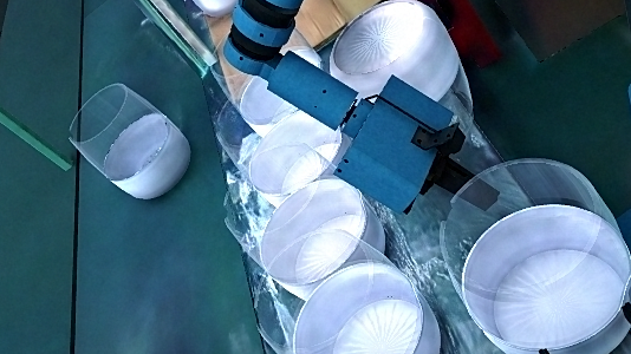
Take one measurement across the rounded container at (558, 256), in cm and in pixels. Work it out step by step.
Real span ≈ 14.5 cm
Opposite edges: (464, 303), (617, 227)
Apparent span = √((617 - 464)² + (303 - 227)²) = 171 px
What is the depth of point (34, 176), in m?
1.490
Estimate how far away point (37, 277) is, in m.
1.238
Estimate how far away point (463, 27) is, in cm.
186.2
